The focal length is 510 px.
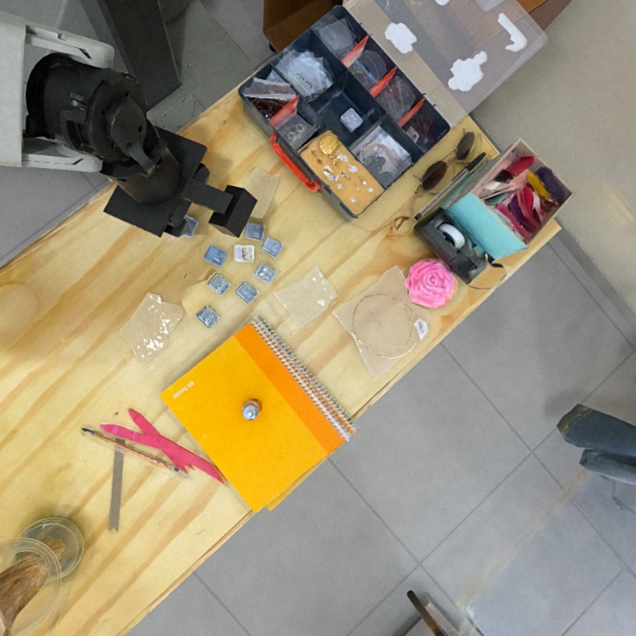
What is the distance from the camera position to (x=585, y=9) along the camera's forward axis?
113.1 centimetres

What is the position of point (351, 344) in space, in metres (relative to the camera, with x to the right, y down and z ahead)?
(0.045, 0.036, 0.679)

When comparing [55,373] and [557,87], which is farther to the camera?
[557,87]

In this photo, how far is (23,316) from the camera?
0.627m

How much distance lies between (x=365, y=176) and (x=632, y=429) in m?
0.913

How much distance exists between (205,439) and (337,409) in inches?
6.67

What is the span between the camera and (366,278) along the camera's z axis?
0.687 m

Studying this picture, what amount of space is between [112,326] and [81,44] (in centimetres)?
36.4

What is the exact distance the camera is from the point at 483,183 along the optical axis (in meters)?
0.641

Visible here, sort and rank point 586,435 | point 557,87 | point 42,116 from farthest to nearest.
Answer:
1. point 557,87
2. point 586,435
3. point 42,116

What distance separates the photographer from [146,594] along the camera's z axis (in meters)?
0.625

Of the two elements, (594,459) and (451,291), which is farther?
(594,459)

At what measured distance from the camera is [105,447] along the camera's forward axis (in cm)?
63.0

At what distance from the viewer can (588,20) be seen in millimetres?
1142

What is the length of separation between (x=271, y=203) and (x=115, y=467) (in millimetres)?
390

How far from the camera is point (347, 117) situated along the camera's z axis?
693 millimetres

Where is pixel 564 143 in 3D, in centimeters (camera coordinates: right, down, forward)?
(70.4, -49.7, 144.3)
